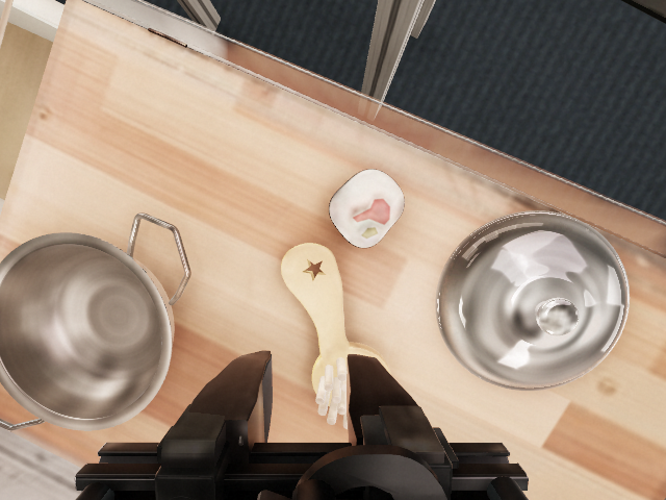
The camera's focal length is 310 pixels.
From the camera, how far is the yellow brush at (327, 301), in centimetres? 15.3 centimetres.
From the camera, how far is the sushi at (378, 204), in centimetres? 13.5 centimetres.
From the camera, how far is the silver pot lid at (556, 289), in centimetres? 14.4 centimetres.
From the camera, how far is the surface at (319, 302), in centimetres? 15.4 centimetres.
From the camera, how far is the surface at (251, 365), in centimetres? 9.7 centimetres.
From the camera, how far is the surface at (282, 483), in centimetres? 6.6 centimetres.
